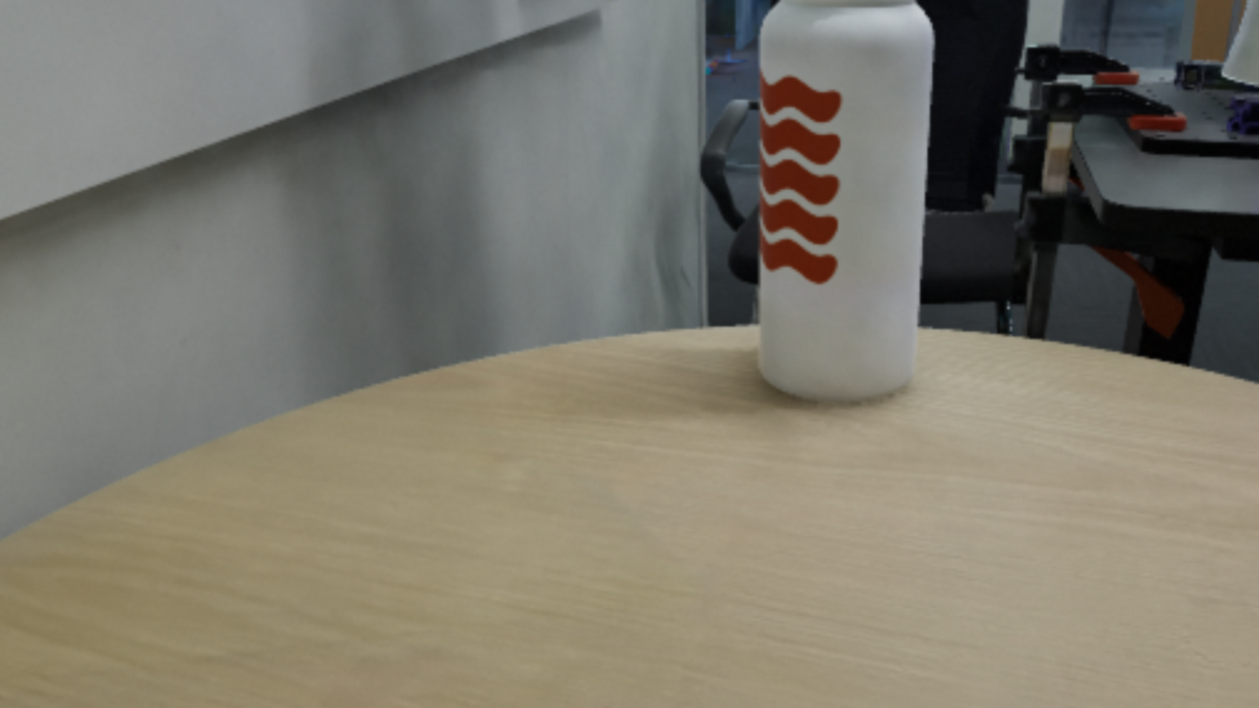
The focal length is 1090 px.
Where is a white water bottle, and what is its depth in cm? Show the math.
Pixel: (818, 53)
Opposite edges: (761, 193), (924, 193)
Size in pixels = 924 - 761 = 163 px
Actual size ≈ 8.7 cm
Depth = focal length · actual size / size in pixels = 1090 · 8.7 / 163 = 58.2 cm
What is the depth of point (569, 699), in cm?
37.4
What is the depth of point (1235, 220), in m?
0.64
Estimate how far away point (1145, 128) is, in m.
0.81
